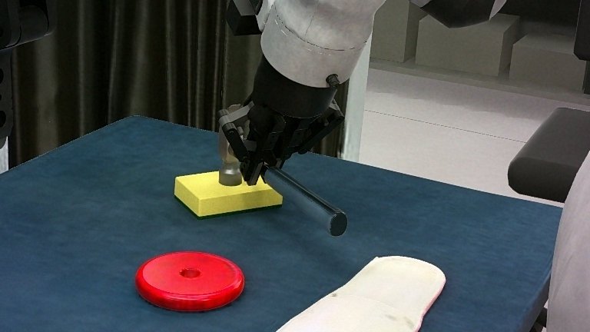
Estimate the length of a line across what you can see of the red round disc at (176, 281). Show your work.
Real size ≈ 9.5 cm
Opposite edges: (135, 281), (244, 281)
Apparent size = 244 − 135 = 109 px
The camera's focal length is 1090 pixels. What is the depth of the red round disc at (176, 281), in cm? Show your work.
Depth = focal length × real size / apparent size = 1090 × 9.5 / 109 = 95.0 cm
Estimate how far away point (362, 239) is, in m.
1.10
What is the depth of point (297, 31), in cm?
90.9
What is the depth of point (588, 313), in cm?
19.8
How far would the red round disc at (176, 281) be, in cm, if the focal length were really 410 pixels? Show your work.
Depth = focal length × real size / apparent size = 410 × 9.5 / 109 = 35.7 cm
